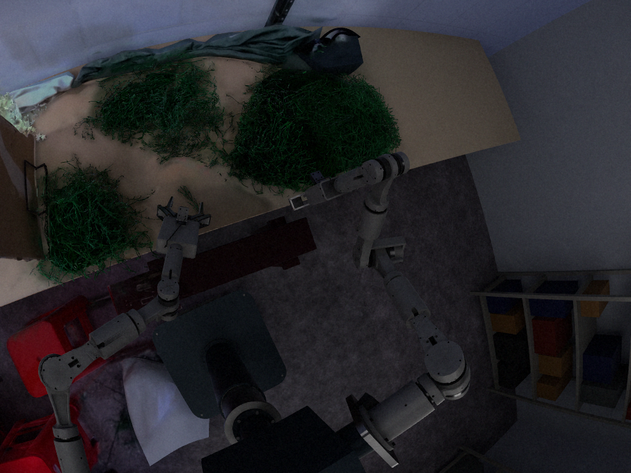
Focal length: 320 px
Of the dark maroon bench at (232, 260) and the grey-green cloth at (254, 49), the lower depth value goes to the grey-green cloth.
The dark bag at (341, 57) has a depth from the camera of 1073 mm.
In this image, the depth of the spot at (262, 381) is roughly 1486 mm.
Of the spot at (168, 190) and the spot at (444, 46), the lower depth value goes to the spot at (168, 190).
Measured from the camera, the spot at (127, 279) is 1063 mm away.
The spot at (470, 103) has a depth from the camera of 1495 mm.
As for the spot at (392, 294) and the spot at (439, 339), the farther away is the spot at (392, 294).
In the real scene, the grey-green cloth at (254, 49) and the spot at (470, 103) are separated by 1155 mm, point to point.
